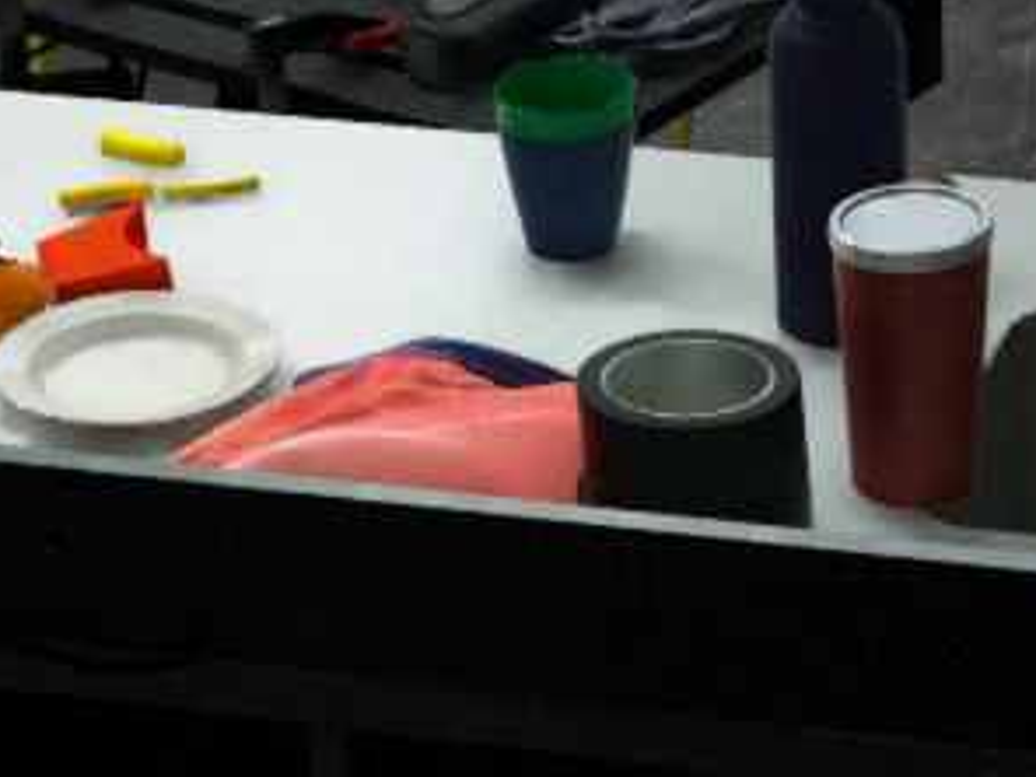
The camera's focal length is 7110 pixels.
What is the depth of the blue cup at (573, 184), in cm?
389.5
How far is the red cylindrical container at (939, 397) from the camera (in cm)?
363.2
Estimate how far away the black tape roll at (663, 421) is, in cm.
355.5
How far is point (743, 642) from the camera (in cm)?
345.2
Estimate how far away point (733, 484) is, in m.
3.553
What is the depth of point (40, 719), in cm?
363.0
